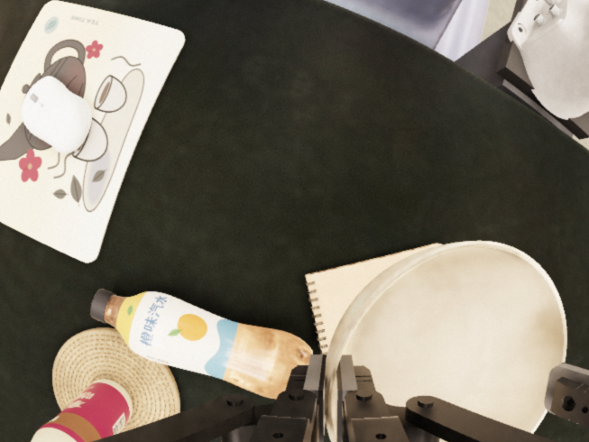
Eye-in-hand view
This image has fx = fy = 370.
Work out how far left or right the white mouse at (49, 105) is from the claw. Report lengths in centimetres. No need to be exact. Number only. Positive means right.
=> -28
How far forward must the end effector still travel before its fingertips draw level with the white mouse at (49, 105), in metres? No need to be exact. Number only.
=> 0.15
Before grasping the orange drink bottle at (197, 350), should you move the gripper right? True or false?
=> False.
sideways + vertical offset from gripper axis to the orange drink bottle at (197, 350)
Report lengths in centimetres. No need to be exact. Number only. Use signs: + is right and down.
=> -12, 5
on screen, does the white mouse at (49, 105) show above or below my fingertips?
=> Above.
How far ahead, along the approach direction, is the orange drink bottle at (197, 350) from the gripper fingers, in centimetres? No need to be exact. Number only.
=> 15
